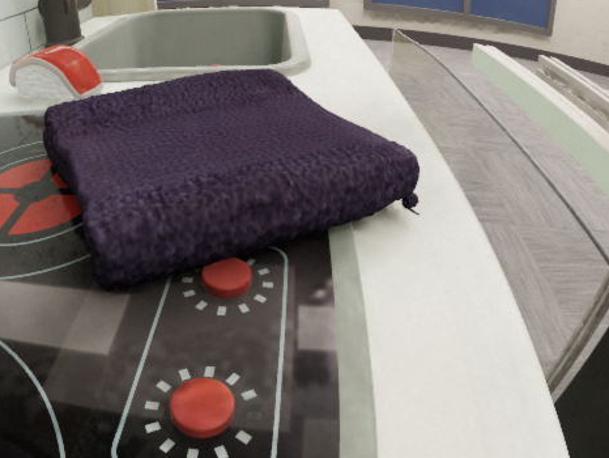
Checking: how far is the folded purple towel at (299, 170) from pixel (297, 238)?
1.8 centimetres.

Tell me the distance from the camera to the folded purple towel at (299, 170).
11.7 centimetres.

What's the depth to pixel (477, 408)?
9.2 centimetres.

